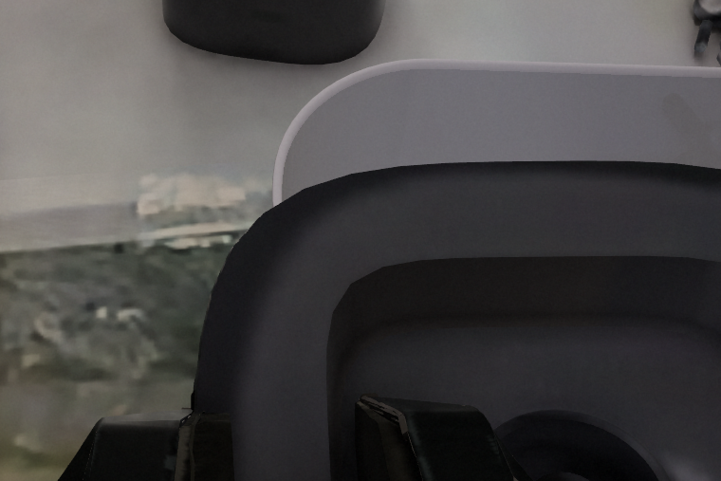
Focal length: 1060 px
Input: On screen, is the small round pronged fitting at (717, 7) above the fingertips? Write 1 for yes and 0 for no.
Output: 1.
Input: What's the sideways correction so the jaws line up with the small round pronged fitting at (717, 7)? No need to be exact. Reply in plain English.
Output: The side-to-side move that centers the gripper on the small round pronged fitting at (717, 7) is 16 cm to the right.
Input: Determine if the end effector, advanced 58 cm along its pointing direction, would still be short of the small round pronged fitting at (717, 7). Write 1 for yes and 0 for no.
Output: 0
